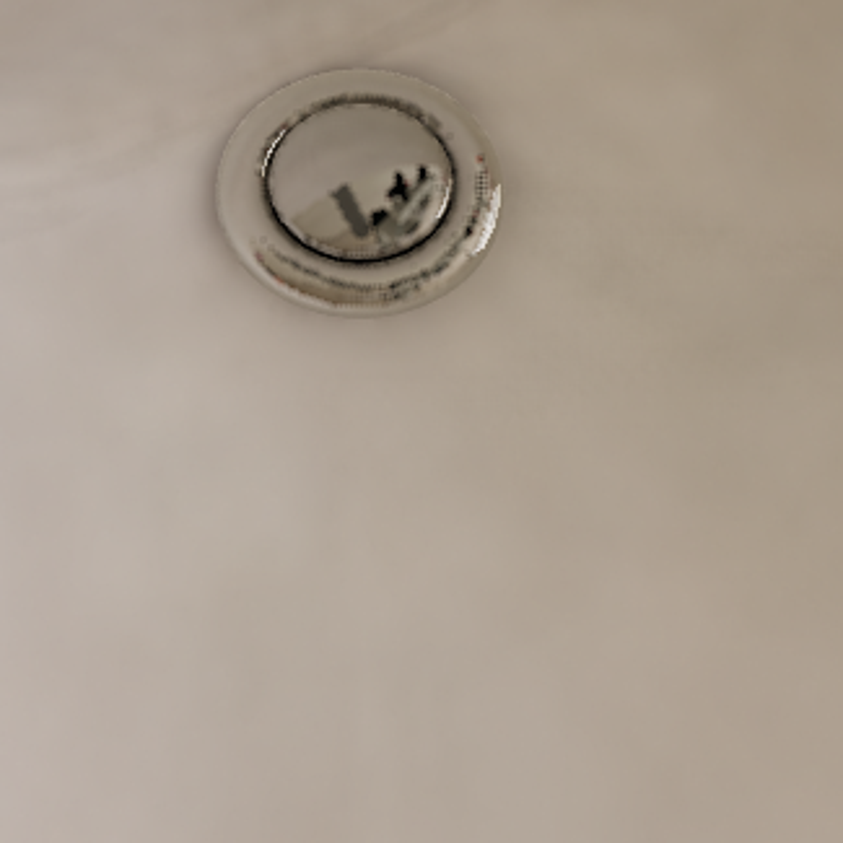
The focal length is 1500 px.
Can you estimate how wide the basin stopper actually is, in inches? Number only. -> 1.3
i need the depth for the basin stopper
In inches, please. Number only. -> 10.7
